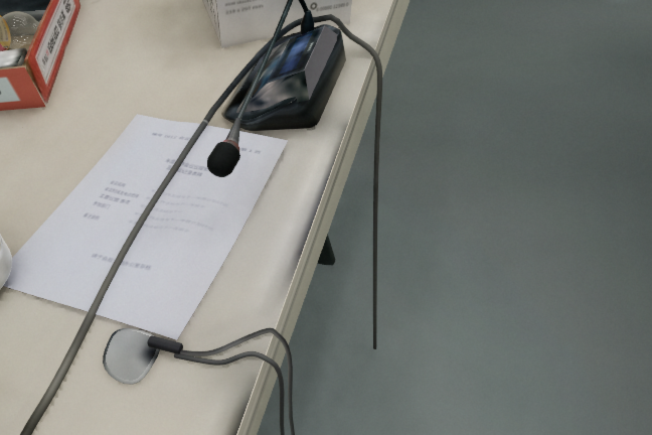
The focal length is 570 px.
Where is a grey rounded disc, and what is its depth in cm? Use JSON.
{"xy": [131, 367], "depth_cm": 50.5}
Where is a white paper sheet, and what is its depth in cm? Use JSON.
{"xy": [166, 277], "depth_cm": 56.7}
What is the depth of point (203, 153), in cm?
70.6
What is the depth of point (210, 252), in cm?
59.1
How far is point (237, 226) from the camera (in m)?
0.620
